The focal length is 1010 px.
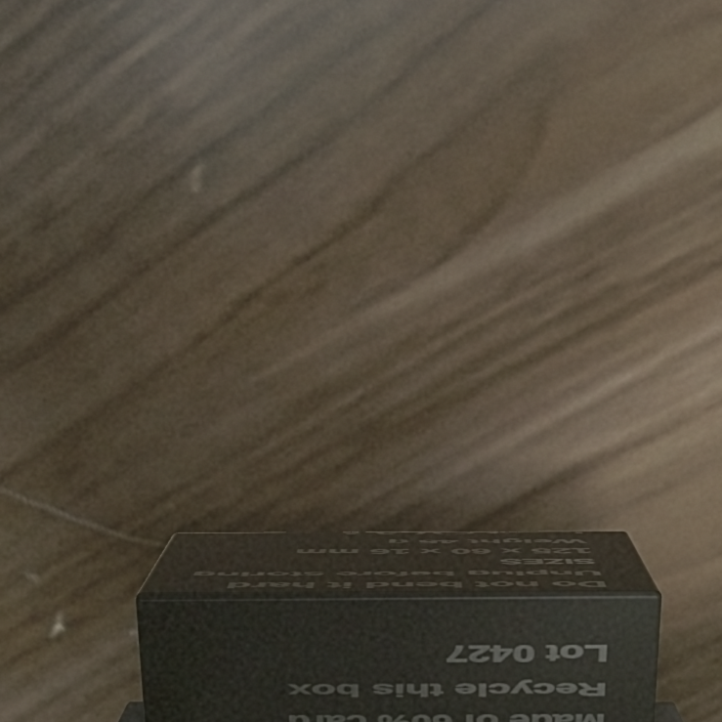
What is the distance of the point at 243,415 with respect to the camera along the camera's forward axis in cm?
20.2

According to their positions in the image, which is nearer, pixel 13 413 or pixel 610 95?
pixel 610 95

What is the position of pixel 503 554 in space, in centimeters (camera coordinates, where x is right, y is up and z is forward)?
(2.0, -2.8, 14.4)

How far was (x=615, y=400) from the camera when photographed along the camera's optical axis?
19.7cm

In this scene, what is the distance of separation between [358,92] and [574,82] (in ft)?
0.128

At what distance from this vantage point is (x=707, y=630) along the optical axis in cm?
21.1

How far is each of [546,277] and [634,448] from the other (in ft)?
0.131

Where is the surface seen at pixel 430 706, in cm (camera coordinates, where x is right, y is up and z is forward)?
(0.9, -4.7, 13.5)

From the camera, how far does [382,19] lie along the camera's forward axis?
179 millimetres

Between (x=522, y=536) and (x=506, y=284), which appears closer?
(x=522, y=536)

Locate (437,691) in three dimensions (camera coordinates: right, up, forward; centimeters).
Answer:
(1.0, -4.4, 13.4)

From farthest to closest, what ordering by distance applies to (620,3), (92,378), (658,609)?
(92,378) > (620,3) > (658,609)

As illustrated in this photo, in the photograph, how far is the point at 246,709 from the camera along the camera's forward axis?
0.136 meters

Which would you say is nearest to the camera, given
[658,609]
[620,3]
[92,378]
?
[658,609]

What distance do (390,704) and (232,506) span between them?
0.265 ft

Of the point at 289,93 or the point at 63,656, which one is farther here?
the point at 63,656

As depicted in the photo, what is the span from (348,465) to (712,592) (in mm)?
82

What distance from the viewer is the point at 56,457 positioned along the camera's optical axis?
0.678 ft

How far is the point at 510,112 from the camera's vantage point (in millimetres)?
183

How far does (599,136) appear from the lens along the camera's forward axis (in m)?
0.183

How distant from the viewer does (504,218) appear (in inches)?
7.42
